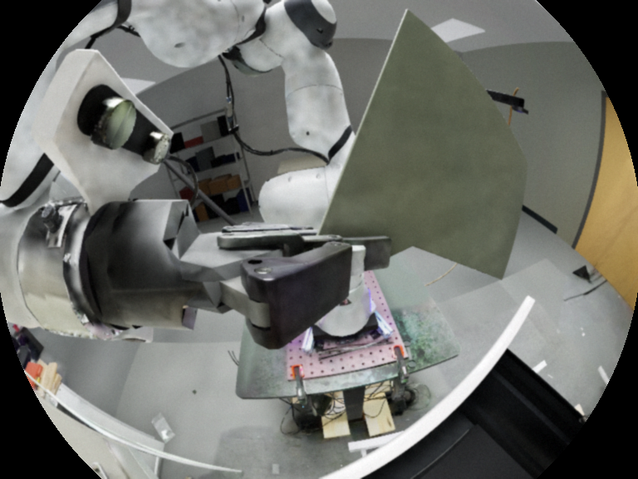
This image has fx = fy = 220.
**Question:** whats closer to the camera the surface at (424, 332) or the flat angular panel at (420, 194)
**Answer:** flat angular panel at (420, 194)

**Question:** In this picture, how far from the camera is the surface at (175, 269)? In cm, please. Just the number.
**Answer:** 7.6

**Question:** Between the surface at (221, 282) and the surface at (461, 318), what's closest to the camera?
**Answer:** surface at (221, 282)

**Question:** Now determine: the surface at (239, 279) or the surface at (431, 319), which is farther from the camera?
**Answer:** surface at (431, 319)

